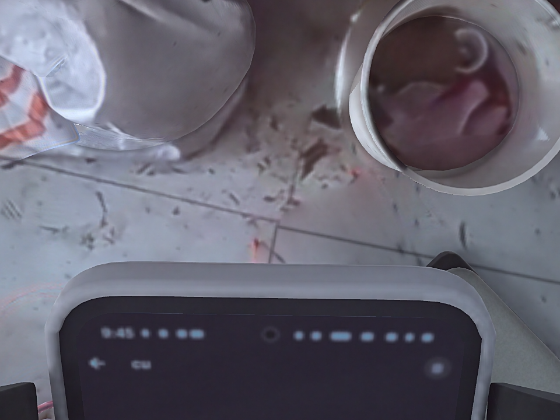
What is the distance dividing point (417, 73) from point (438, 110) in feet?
0.21

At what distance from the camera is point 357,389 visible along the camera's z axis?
5.32 inches

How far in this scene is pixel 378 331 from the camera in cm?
13.0

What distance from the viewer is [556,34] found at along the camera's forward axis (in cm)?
93.7

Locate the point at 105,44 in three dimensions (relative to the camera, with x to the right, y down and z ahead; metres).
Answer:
(-0.223, -0.212, 0.917)

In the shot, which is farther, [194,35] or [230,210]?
[230,210]

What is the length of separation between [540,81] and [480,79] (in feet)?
0.30

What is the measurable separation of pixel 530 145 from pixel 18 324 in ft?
3.07

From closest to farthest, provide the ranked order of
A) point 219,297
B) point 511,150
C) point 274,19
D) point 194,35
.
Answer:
1. point 219,297
2. point 194,35
3. point 511,150
4. point 274,19

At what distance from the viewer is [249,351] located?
13.2cm

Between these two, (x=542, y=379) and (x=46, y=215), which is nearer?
(x=542, y=379)

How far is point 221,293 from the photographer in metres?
0.13

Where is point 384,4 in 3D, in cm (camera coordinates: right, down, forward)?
(18.4, -36.3, 127.4)

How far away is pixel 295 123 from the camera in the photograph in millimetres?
1290

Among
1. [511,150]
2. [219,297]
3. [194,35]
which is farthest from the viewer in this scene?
[511,150]

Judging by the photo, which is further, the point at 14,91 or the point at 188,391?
the point at 14,91

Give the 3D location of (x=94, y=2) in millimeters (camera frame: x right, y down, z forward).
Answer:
(-234, -262, 906)

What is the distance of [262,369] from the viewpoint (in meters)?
0.13

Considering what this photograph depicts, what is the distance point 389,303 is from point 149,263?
44 millimetres

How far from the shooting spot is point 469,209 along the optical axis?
51.39 inches

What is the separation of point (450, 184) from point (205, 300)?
0.89m

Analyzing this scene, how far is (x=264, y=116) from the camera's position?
1.29 metres
